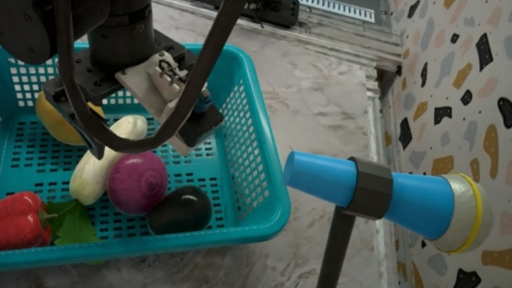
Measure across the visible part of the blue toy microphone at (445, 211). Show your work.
Physical size ~ 6.0 cm
Opposite edges: (391, 200), (493, 221)
Size in the image = sqrt((493 - 391)**2 + (221 - 200)**2) = 104 px
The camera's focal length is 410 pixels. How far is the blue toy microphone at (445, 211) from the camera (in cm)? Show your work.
Depth = focal length * physical size / size in the image = 410 * 6.0 / 104 = 23.7 cm
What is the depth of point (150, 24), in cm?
34.6
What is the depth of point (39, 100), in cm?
50.3
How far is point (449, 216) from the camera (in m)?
0.244
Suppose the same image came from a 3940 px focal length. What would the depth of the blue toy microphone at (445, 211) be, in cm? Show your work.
Depth = focal length * physical size / size in the image = 3940 * 6.0 / 104 = 227.3 cm
